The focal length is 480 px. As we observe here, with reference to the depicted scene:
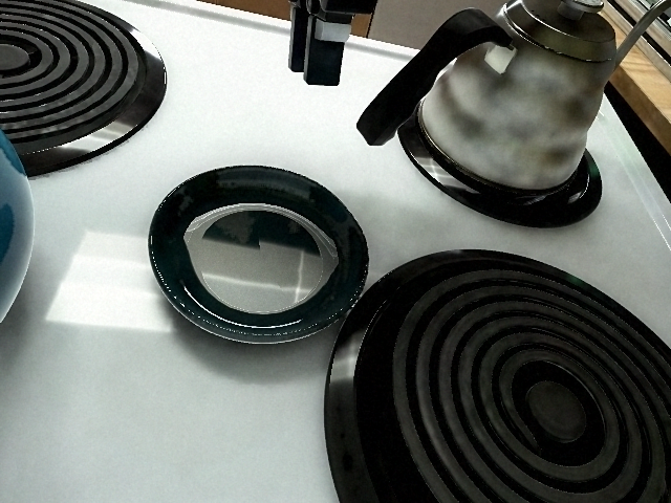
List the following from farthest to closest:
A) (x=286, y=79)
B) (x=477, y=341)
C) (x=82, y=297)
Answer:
1. (x=286, y=79)
2. (x=477, y=341)
3. (x=82, y=297)

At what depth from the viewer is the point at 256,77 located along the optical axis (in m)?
0.424

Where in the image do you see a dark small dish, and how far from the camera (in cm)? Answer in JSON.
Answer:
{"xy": [259, 245], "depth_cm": 29.8}

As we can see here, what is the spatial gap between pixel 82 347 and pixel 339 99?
29.6 centimetres

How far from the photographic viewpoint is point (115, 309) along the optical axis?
0.842ft

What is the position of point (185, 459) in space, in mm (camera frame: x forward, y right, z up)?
(217, -69, -95)

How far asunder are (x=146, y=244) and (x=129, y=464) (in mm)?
126

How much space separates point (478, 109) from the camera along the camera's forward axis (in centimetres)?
35.3

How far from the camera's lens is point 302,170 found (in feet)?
1.176

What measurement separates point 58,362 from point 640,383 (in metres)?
0.322

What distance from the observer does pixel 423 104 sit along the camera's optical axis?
1.370ft

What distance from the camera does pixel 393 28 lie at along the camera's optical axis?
1570mm

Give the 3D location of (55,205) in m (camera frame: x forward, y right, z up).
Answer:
(0.291, -0.171, 0.028)

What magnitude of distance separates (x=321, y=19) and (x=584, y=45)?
0.589 feet

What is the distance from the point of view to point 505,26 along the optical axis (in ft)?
1.090

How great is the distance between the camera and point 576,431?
256mm

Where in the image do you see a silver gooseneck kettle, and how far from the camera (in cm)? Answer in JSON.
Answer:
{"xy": [490, 105], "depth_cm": 34.6}

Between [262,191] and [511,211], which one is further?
[511,211]

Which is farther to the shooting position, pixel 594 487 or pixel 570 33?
pixel 570 33
